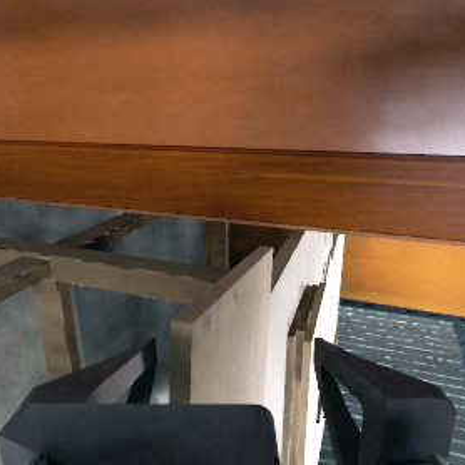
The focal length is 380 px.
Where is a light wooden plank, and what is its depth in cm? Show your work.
Location: (288, 425)
Edge pixels: (281, 453), (300, 299)
Apparent span = √((300 − 281)² + (453 − 299)²) = 155 px
Real span ≈ 21.1 cm
Depth = focal length × real span ÷ apparent span = 380 × 21.1 ÷ 155 = 51.7 cm
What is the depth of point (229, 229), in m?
2.18
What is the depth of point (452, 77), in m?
0.42
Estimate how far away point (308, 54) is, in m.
0.47
